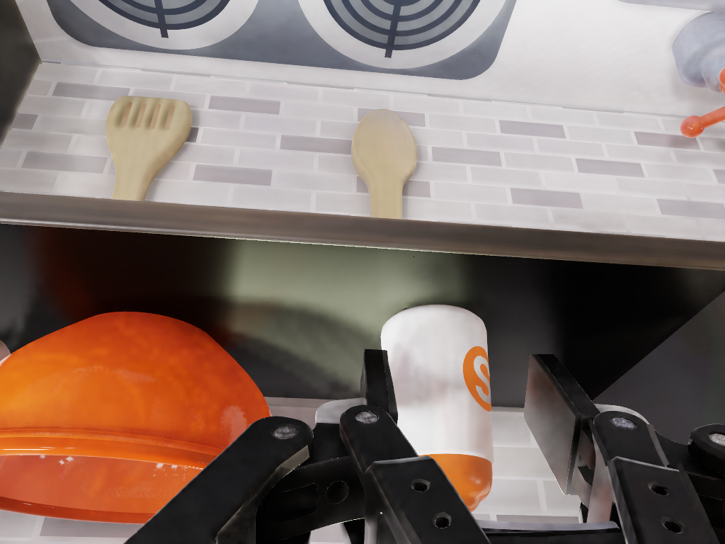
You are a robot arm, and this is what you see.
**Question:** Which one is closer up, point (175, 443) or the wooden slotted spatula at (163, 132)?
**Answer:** point (175, 443)

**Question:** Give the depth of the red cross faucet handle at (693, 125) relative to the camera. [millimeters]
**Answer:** 314 millimetres

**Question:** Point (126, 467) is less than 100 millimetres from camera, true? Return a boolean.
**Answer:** false

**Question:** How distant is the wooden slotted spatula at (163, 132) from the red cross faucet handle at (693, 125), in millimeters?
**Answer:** 292 millimetres

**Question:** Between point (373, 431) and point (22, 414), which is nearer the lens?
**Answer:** point (373, 431)

